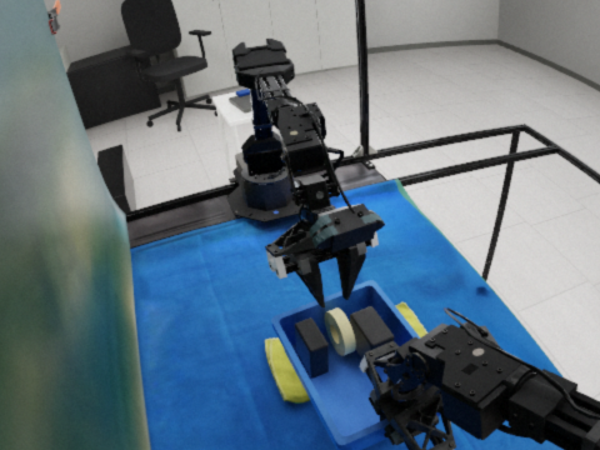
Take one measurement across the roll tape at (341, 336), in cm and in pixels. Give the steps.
Physical size ≈ 6.9 cm
Edge pixels: (332, 310), (348, 353)
Apparent size = √((348 - 332)² + (353 - 310)²) = 46 px
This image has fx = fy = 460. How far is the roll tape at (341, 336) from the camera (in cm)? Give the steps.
Distance = focal length · physical size / apparent size = 460 · 6.9 / 46 = 69.0 cm
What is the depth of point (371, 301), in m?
0.714
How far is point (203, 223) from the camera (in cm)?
115.1
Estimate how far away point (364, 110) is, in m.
1.156
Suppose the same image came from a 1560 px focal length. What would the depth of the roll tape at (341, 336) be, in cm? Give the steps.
Distance = focal length · physical size / apparent size = 1560 · 6.9 / 46 = 234.0 cm
